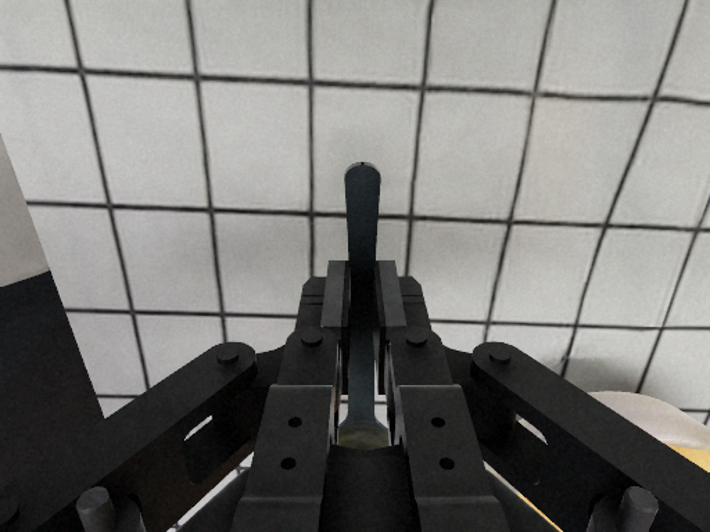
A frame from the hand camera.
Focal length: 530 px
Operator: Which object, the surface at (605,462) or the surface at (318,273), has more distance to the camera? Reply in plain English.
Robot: The surface at (318,273) is the more distant one.
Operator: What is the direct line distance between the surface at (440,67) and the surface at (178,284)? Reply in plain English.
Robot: ~13 cm
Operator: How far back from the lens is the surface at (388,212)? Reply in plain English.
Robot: That's 20 cm.
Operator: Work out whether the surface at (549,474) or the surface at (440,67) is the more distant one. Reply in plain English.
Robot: The surface at (440,67) is the more distant one.
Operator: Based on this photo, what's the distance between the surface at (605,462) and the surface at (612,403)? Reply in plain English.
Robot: Around 13 cm, point to point.
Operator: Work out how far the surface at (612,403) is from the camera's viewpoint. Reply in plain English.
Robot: That's 21 cm.
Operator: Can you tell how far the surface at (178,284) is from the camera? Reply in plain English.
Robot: Depth: 22 cm.
